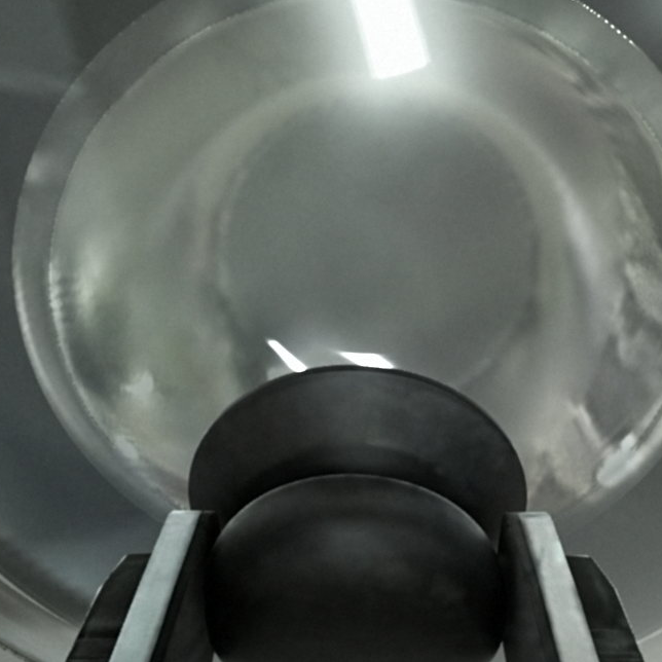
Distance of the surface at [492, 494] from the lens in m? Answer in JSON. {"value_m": 0.103}
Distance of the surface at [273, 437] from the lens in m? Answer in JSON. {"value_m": 0.100}
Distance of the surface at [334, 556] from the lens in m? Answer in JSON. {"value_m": 0.083}
